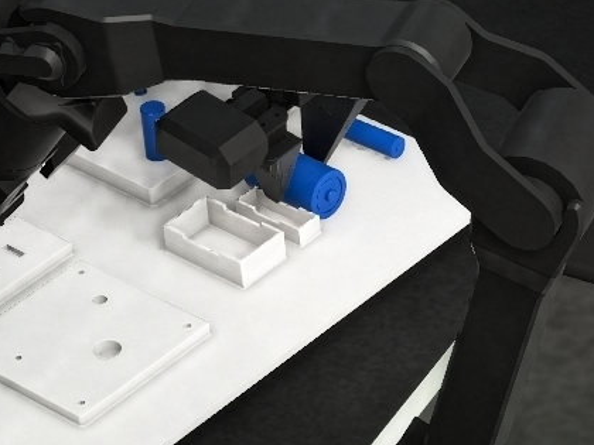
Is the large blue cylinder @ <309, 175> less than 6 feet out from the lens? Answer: No
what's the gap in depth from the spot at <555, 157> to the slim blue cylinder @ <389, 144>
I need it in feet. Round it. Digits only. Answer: 2
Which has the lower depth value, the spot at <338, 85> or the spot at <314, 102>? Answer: spot at <338, 85>
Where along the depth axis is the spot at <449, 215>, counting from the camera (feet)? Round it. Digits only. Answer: 8
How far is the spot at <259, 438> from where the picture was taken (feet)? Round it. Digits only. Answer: 7
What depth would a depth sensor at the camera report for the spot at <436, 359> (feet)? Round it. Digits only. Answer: 8
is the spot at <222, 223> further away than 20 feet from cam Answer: No
